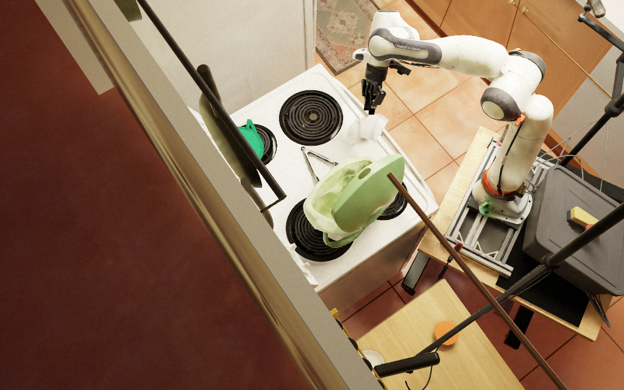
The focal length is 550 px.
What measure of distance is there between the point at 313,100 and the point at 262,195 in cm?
44.3

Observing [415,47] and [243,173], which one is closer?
[243,173]

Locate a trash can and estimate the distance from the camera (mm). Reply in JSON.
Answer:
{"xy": [345, 211], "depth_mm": 1572}

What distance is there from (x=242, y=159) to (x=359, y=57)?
37.12 inches

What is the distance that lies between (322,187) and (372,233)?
288 millimetres

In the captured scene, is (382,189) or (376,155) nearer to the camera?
(382,189)

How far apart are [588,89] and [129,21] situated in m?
2.14

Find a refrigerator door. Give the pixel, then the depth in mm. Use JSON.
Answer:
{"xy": [311, 20], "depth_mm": 2340}

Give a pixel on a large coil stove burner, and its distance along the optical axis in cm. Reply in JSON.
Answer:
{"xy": [314, 116], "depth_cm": 212.0}

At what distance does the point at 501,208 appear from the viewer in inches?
80.55

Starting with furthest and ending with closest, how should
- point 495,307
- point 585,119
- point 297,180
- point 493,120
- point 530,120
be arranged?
point 493,120
point 585,119
point 297,180
point 530,120
point 495,307

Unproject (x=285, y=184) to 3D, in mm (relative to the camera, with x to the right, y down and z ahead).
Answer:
(-97, -37, 2024)

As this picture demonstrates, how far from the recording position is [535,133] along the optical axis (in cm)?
158.7

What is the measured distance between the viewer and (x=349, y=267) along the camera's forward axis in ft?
6.24

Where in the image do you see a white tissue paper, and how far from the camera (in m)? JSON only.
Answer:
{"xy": [357, 133], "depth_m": 2.098}

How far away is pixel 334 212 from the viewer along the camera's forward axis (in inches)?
61.12

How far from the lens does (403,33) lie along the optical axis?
5.612 feet

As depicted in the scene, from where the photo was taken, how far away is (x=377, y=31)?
1688 millimetres

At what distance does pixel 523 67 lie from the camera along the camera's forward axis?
1.52 metres

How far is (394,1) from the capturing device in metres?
3.47

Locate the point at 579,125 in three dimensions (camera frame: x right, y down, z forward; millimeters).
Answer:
(1345, -351, 2780)
